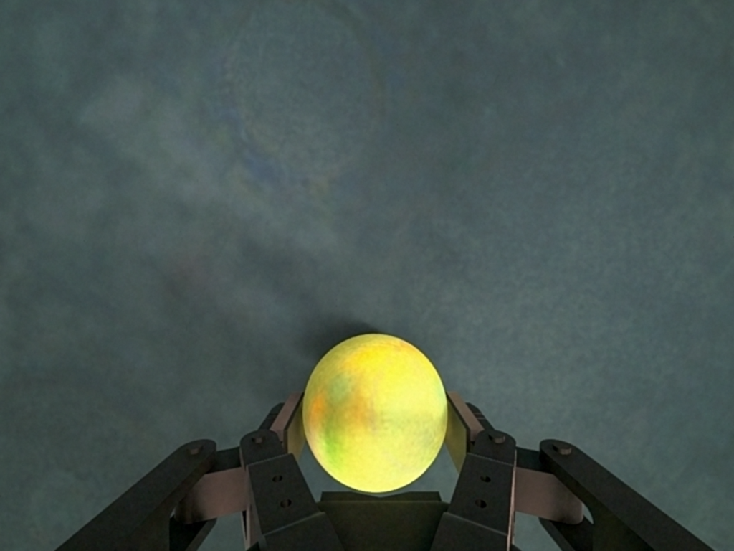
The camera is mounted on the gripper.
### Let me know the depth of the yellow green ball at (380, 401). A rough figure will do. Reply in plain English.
The yellow green ball at (380, 401) sits about 11 cm away.

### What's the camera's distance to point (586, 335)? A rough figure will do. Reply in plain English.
Approximately 18 cm.

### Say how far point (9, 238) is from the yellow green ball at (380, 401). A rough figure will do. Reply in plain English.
23 cm

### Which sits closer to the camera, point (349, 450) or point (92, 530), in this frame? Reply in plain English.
Closer: point (92, 530)

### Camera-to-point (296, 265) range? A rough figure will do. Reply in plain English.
It's about 18 cm away.

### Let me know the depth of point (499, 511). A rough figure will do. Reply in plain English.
7 cm.

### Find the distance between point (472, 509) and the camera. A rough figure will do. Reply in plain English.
Maybe 7 cm.

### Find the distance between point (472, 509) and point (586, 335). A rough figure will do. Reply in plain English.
Estimated: 15 cm.

